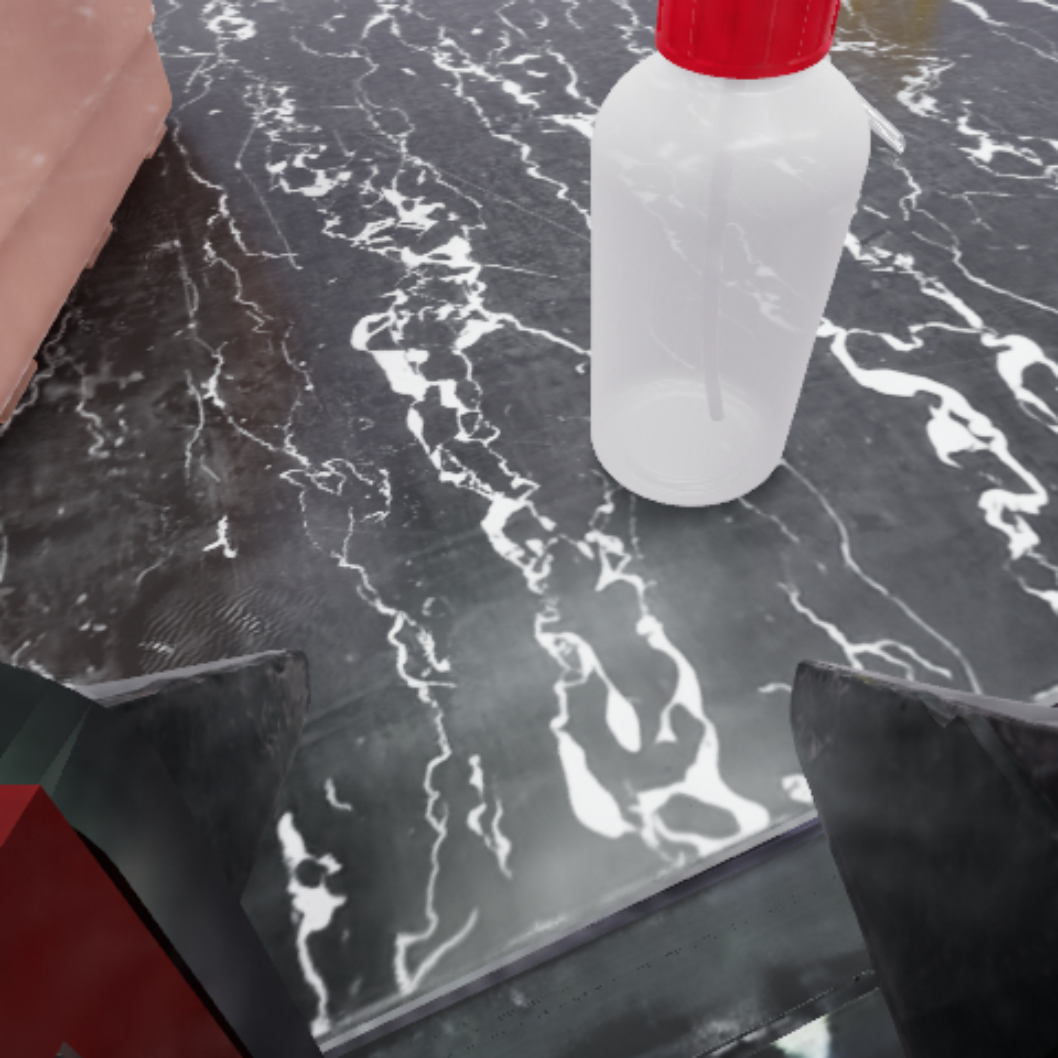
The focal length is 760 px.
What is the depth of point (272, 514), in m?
0.229
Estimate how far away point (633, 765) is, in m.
0.179
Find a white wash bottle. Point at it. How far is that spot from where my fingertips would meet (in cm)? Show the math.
Where the fingertips would meet: at (545, 643), depth ~ 13.4 cm
White wash bottle: at (684, 184), depth ~ 14.7 cm
Ahead = object depth - fingertip depth = 14.7 - 13.4 = 1.3 cm
Right of the fingertips ~ 2.7 cm
Down from the fingertips ~ -8.7 cm
Total distance = sqrt(ahead**2 + right**2 + down**2) = sqrt(1.3**2 + 2.7**2 + (-8.7)**2) = 9.2 cm
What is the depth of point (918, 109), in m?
0.364
